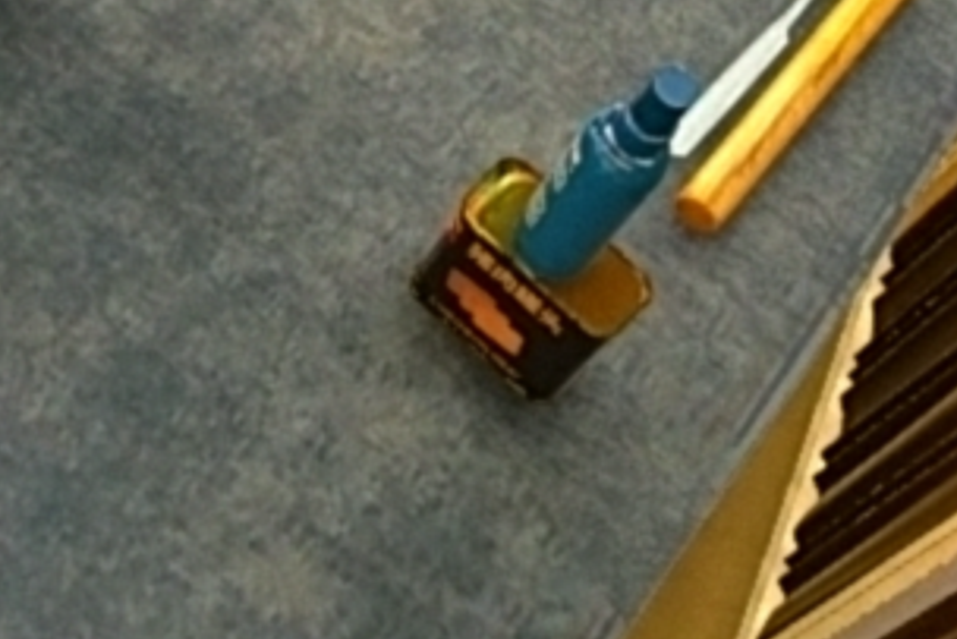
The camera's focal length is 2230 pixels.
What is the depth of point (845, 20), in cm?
124.8
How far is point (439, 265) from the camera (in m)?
1.067
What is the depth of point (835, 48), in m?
1.235
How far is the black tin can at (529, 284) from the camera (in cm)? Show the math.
True size ≈ 9.4 cm
Edge pixels: (453, 214), (601, 350)
Size in pixels = √((601 − 453)² + (350 − 214)²) = 201 px
Depth = focal length × true size / size in pixels = 2230 × 9.4 / 201 = 104.3 cm
